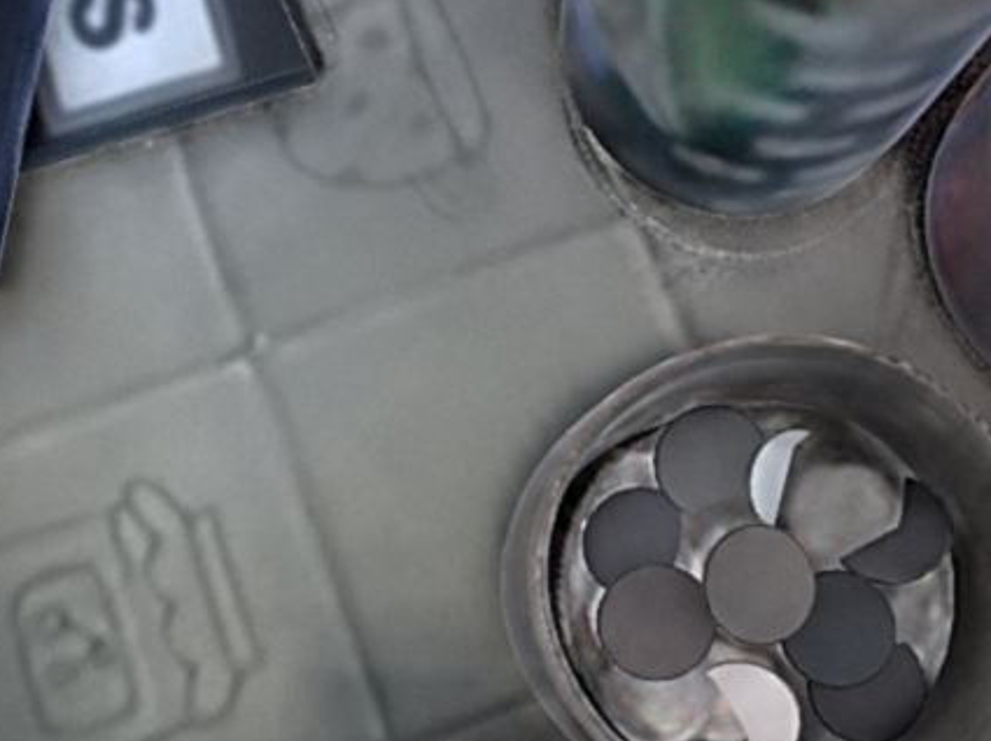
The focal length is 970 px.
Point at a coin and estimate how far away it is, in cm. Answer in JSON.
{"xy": [656, 604], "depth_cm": 19.7}
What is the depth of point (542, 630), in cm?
17.1
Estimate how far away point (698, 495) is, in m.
0.20
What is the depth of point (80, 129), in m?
0.23
